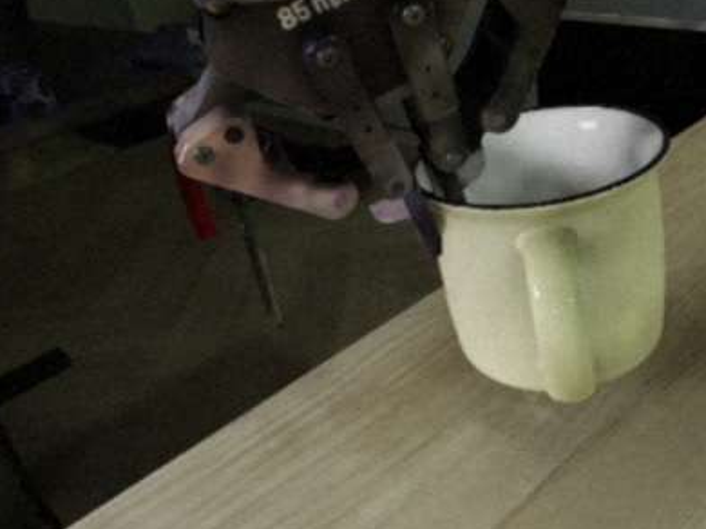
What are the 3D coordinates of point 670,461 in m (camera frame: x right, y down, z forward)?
(0.126, 0.078, 0.274)

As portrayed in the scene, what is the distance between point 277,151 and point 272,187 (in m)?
0.014

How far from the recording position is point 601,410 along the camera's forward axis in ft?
1.002

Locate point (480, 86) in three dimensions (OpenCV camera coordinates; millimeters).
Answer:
(43, -59, 233)

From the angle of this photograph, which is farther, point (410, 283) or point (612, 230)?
point (410, 283)

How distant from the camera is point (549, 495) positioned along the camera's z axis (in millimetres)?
272

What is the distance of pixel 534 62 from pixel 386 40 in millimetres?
50

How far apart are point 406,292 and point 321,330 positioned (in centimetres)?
23.3

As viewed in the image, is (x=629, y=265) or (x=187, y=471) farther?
(x=187, y=471)

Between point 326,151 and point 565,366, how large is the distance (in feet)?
0.343

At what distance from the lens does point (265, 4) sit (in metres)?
0.184

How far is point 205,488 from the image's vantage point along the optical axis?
0.316 m

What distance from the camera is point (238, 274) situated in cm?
201.1

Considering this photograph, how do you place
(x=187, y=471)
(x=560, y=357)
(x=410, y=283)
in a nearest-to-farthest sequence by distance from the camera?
(x=560, y=357), (x=187, y=471), (x=410, y=283)

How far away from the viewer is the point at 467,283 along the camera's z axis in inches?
10.14

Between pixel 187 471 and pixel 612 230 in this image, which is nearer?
pixel 612 230

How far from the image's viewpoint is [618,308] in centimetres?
24.5

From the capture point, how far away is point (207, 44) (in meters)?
0.192

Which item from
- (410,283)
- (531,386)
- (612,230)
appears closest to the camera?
(612,230)

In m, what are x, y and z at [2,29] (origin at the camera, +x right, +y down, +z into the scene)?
(-0.418, -0.283, 0.897)

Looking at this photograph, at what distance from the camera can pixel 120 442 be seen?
1.474 meters

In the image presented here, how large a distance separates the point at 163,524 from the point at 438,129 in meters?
0.198

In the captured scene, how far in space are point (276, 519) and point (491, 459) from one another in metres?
0.090
